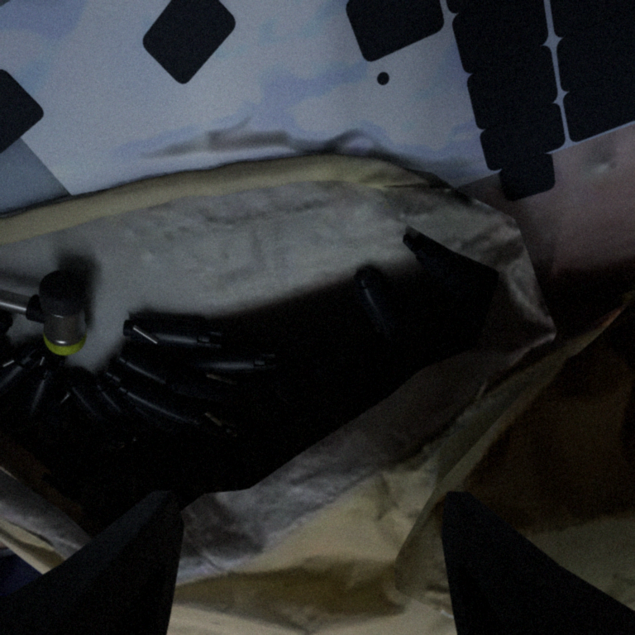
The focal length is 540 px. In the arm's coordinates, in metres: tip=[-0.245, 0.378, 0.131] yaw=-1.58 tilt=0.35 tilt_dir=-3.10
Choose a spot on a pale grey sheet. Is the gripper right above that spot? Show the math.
Pale grey sheet: at (26, 167)
Going straight down, the gripper lands at: (307, 134)
Offset right in the image ≈ -0.144 m
Offset up in the image ≈ -0.018 m
Image right, in the arm's axes = (cos(yaw), sin(yaw)) = (cos(-1.58), sin(-1.58)) = (-0.009, -1.000)
Image up, in the arm's axes = (-sin(yaw), cos(yaw)) = (1.000, -0.009)
Move = offset right × image right + offset up × image up = -0.144 × (-0.009, -1.000) + (-0.018) × (1.000, -0.009) = (-0.017, 0.144) m
Target = tip + move = (-0.245, 0.378) + (-0.017, 0.144) = (-0.262, 0.522) m
Distance to move = √((-0.017)² + 0.144²) = 0.145 m
Lined up (within 0.02 m)? 0.145 ≥ 0.02, so no
